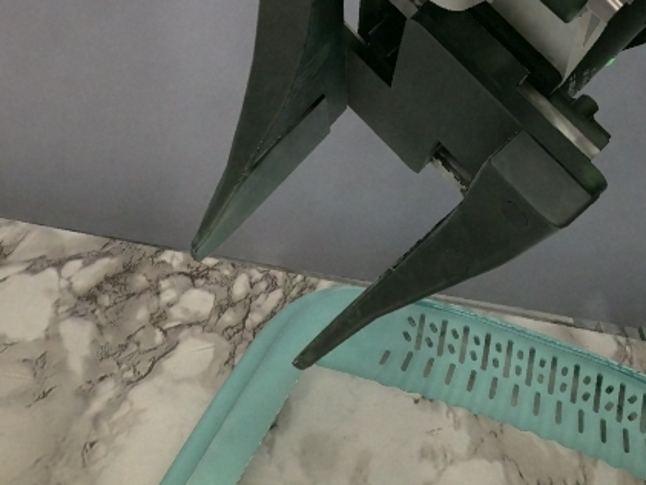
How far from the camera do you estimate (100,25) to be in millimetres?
414

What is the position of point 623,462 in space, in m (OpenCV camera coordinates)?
(0.168, 0.123, 0.369)

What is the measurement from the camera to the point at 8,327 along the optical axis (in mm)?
375

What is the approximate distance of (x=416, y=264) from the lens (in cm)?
19.5

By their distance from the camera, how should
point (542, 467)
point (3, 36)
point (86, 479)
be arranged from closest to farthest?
point (86, 479)
point (542, 467)
point (3, 36)

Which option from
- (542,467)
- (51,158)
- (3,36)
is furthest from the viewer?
(51,158)

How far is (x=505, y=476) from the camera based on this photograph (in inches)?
13.84

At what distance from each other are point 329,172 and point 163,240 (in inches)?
5.53

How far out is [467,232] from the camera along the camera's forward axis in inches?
6.94

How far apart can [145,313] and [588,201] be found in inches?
11.98

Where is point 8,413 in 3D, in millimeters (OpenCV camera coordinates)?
(-155, 84, 333)

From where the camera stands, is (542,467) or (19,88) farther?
(19,88)

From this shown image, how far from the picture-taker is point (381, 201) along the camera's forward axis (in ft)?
1.568

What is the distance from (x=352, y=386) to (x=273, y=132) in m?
0.211

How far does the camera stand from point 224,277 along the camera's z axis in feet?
1.429

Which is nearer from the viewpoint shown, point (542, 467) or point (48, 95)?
point (542, 467)

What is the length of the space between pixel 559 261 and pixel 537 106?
1.212 ft

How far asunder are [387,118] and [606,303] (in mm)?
370

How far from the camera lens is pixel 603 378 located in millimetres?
408

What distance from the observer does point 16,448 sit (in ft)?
1.048

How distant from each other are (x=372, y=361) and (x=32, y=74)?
0.284m

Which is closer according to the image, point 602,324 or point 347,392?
point 347,392

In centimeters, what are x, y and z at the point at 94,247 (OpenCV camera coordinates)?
(-14.8, 0.3, 43.6)
